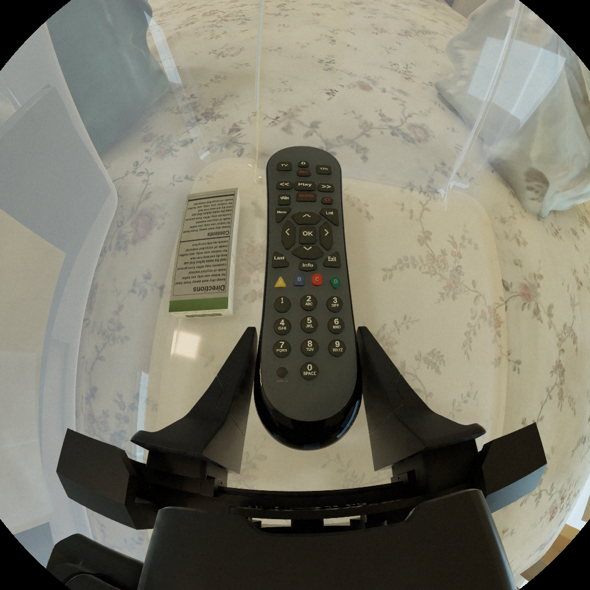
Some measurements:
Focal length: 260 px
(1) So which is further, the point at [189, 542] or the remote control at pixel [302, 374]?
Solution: the remote control at pixel [302, 374]
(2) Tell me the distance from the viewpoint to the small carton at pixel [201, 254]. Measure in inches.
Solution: around 7.0 inches
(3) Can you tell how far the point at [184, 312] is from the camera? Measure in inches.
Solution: around 6.7 inches
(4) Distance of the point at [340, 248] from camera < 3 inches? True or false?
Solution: false
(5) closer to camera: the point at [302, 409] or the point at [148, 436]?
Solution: the point at [148, 436]
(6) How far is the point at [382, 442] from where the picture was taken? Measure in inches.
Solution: around 3.7 inches
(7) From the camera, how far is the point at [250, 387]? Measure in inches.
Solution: around 4.6 inches
